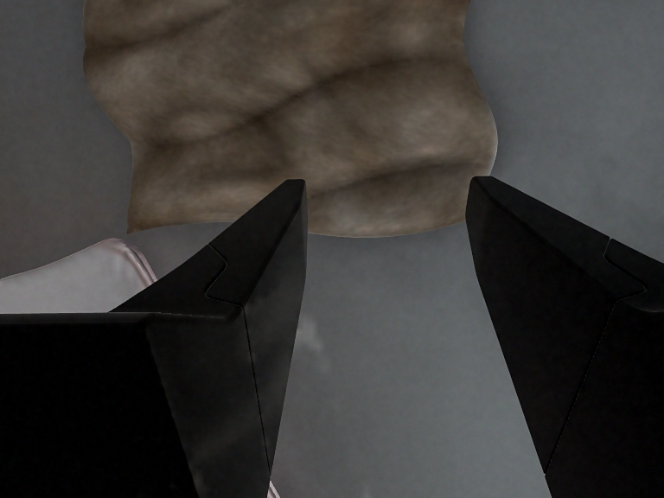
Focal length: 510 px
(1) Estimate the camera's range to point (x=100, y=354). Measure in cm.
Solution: 3.8 cm.
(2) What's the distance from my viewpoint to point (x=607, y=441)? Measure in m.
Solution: 0.065 m.
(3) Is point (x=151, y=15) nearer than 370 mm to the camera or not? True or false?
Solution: True.
